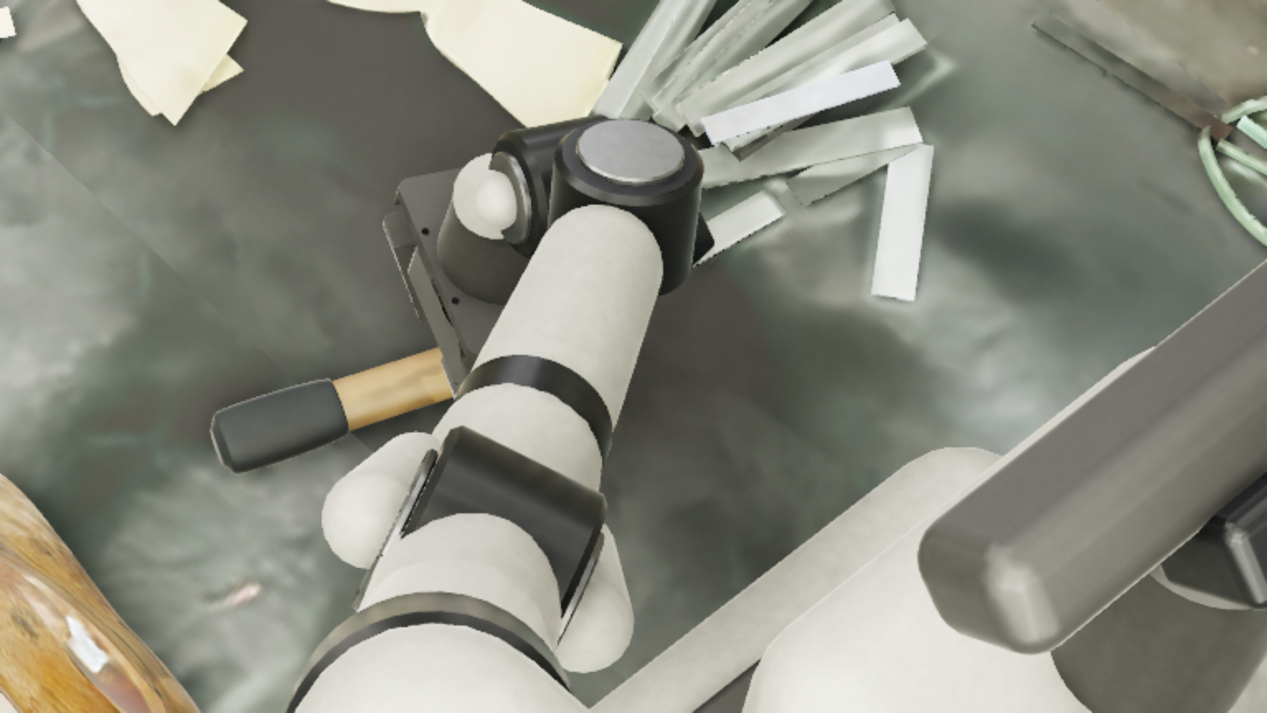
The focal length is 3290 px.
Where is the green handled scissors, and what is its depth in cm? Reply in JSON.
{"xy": [1068, 35], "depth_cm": 178.3}
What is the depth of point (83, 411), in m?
1.63
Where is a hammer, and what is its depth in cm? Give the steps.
Pixel: (332, 405)
Opposite edges: (321, 379), (341, 438)
Span in the image = sqrt((341 - 321)**2 + (438 - 379)**2) = 62 px
Physical span ~ 3.1 cm
Distance = focal length * physical span / span in the image = 3290 * 3.1 / 62 = 164.5 cm
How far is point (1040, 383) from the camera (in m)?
1.69
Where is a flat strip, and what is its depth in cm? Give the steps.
Pixel: (835, 93)
Opposite edges: (706, 132), (894, 72)
Span in the image = sqrt((894 - 706)**2 + (132 - 72)**2) = 197 px
Physical span ~ 10.9 cm
Distance = focal length * physical span / span in the image = 3290 * 10.9 / 197 = 182.0 cm
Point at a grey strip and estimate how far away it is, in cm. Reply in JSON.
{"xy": [805, 192], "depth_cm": 172.6}
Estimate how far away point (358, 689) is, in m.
0.89
